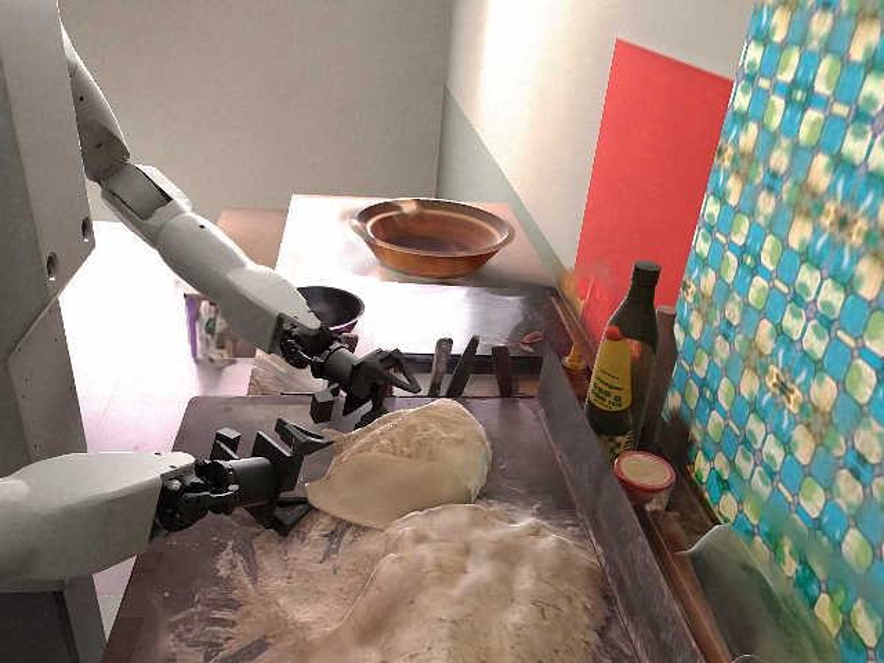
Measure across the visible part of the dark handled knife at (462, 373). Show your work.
Real size ≈ 10.7 cm
Opposite edges: (449, 397), (479, 343)
Apparent size = √((479 − 449)² + (397 − 343)²) = 62 px
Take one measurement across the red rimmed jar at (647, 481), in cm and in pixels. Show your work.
Real size ≈ 7.4 cm
Opposite edges: (617, 459), (668, 497)
Apparent size = √((668 − 617)² + (497 − 459)²) = 64 px
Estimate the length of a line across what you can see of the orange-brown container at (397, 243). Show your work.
Real size ≈ 35.5 cm
Opposite edges: (361, 237), (515, 237)
Apparent size = 515 − 361 = 154 px
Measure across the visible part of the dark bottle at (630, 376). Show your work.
Real size ≈ 7.6 cm
Opposite edges: (594, 368), (651, 381)
Apparent size = √((651 − 594)² + (381 − 368)²) = 58 px
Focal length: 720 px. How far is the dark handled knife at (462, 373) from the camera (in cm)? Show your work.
Distance from the camera = focal length × real size / apparent size = 720 × 10.7 / 62 = 124.3 cm
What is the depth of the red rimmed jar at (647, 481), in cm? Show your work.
Distance from the camera = focal length × real size / apparent size = 720 × 7.4 / 64 = 83.2 cm
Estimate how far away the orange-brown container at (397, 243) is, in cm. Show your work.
Distance from the camera = focal length × real size / apparent size = 720 × 35.5 / 154 = 166.0 cm
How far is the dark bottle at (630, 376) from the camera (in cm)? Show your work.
Distance from the camera = focal length × real size / apparent size = 720 × 7.6 / 58 = 94.3 cm
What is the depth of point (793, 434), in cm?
80.2
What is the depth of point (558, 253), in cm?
169.8
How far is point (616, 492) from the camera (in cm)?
87.7
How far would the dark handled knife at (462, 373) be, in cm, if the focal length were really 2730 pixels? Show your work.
Distance from the camera = focal length × real size / apparent size = 2730 × 10.7 / 62 = 471.1 cm
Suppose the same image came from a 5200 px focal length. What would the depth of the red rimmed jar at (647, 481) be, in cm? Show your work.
Distance from the camera = focal length × real size / apparent size = 5200 × 7.4 / 64 = 601.2 cm
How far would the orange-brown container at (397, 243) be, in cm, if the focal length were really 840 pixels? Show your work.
Distance from the camera = focal length × real size / apparent size = 840 × 35.5 / 154 = 193.6 cm
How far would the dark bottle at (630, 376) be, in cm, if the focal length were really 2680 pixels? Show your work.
Distance from the camera = focal length × real size / apparent size = 2680 × 7.6 / 58 = 351.2 cm
